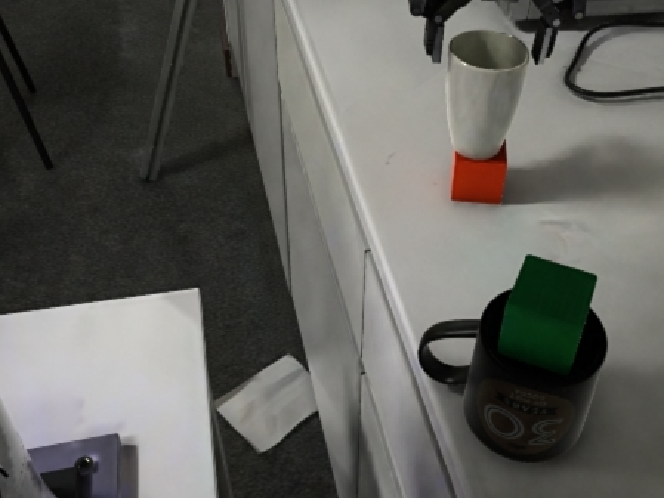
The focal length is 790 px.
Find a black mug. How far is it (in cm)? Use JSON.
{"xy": [550, 423], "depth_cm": 52.6}
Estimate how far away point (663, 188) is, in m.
0.807
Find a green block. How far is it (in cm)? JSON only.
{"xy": [553, 294], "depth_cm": 49.9}
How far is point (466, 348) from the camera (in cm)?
62.9
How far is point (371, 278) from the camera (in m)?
0.778
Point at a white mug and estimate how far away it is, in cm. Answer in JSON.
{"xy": [472, 82], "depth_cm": 66.3}
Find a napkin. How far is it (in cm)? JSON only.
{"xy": [280, 390], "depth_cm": 162.2}
